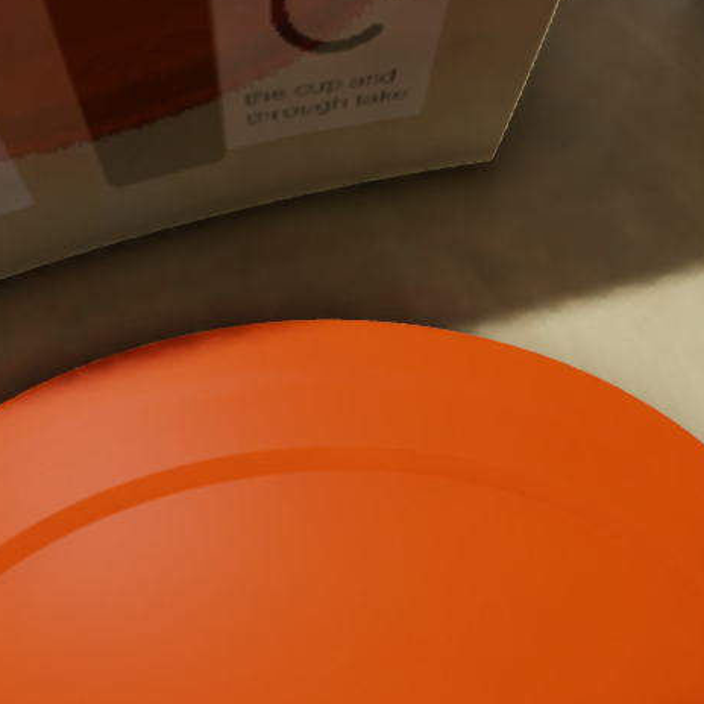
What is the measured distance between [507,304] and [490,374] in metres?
0.02

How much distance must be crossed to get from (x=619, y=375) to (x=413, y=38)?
5.4 cm

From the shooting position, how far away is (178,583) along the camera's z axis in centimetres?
5.4

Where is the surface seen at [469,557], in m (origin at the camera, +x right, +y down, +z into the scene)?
(0.013, 0.021, 0.059)

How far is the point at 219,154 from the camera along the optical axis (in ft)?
0.24

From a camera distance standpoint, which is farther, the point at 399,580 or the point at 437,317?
the point at 437,317

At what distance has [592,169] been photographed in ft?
0.33

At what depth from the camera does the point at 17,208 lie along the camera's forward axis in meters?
0.07

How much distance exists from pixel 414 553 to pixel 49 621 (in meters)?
0.04

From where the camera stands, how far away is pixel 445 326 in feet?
0.27

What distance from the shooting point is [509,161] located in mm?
97

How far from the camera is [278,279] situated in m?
0.08

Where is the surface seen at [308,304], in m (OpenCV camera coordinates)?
(-0.006, -0.007, 0.081)

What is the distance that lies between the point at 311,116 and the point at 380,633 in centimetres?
6.2

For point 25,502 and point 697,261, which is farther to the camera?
point 697,261

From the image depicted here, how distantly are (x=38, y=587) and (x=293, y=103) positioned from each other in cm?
6.4

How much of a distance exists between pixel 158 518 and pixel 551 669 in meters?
0.04

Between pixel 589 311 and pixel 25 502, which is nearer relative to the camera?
pixel 25 502

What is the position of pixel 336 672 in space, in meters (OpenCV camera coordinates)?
(-0.001, 0.031, 0.052)

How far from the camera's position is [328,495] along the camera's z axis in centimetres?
6.0

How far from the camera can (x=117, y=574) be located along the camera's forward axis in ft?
0.18
